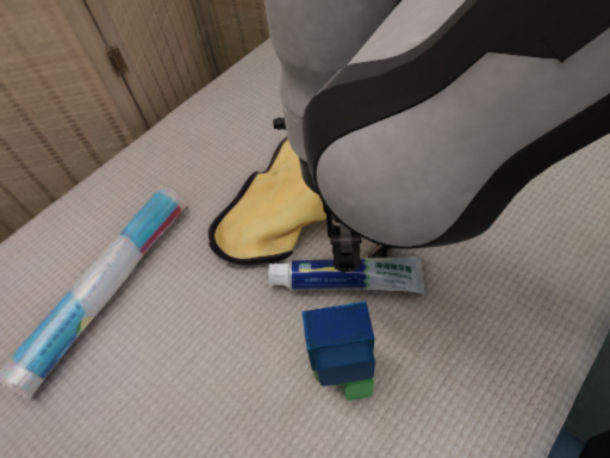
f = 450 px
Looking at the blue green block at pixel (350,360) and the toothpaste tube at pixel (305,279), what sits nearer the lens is the blue green block.
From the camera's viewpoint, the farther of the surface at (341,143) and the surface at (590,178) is the surface at (590,178).
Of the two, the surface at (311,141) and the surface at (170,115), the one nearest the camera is the surface at (311,141).
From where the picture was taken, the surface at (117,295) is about 0.601 m away.
